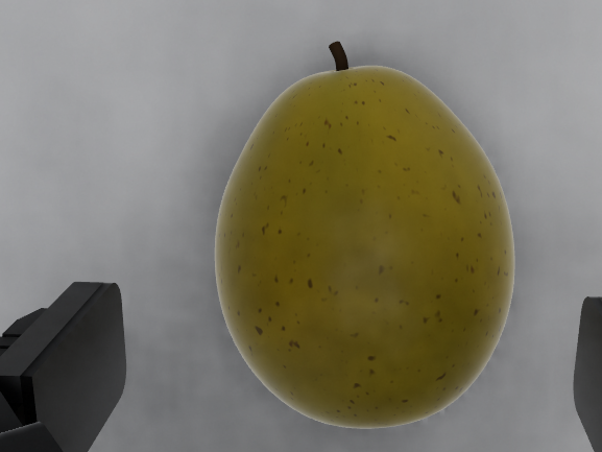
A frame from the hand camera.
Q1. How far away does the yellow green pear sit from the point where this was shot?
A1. 13.4 centimetres.

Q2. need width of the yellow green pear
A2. 5.6 centimetres.

